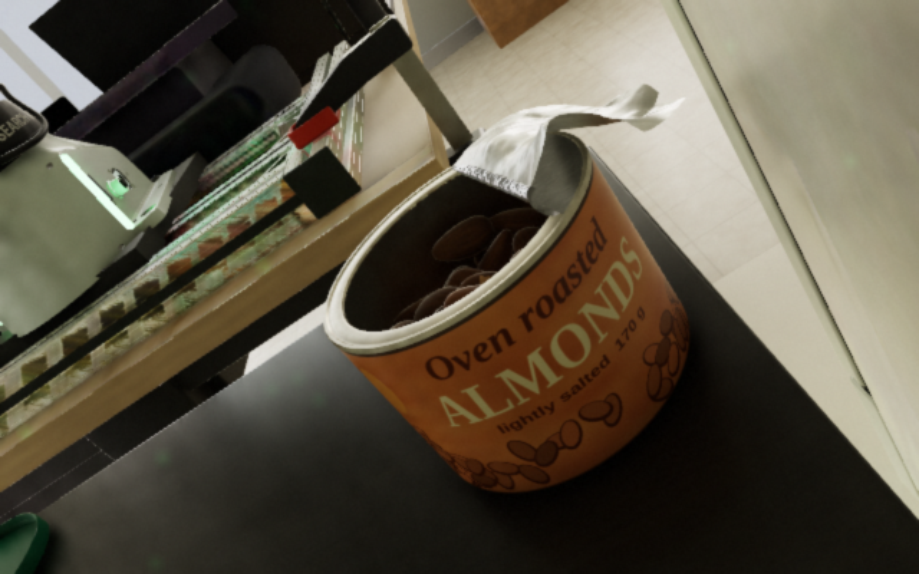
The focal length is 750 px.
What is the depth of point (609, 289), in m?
0.179
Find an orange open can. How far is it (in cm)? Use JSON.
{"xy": [554, 312], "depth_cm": 17.1}
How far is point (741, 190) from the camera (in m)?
1.551
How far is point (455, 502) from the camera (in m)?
0.214
